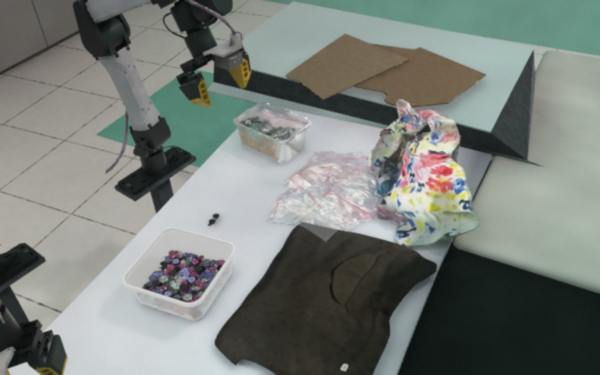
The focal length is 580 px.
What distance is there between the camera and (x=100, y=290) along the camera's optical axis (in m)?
1.213

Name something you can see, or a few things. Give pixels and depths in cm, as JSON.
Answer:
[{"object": "folded dark brown trousers", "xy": [288, 320], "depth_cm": 109.9}, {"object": "flat brown sheet", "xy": [351, 57], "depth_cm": 169.0}, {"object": "square translucent plastic container", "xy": [222, 248], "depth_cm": 121.3}, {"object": "rectangular clear plastic container", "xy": [272, 146], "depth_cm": 150.5}]

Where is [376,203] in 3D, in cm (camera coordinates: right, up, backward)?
(18.1, -3.9, -137.6)

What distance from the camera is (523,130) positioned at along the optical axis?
4.967ft

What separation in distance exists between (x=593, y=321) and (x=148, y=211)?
4.366 ft

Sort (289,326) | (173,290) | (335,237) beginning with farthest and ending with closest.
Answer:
1. (335,237)
2. (173,290)
3. (289,326)

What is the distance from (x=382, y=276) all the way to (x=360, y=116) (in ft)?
1.988

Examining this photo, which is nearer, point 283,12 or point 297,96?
point 297,96

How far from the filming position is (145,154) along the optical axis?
1421 millimetres

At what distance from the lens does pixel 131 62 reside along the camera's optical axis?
133.0 centimetres

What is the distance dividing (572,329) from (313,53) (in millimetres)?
1076

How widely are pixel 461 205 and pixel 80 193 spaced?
1.327m

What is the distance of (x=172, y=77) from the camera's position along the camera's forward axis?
2613mm

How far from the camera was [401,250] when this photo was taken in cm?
122.9

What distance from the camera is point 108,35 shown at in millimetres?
1264

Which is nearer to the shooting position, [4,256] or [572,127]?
[4,256]

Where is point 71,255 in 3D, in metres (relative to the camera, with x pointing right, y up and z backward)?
(-0.691, -0.206, -1.755)

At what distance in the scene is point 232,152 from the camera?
157.8 cm
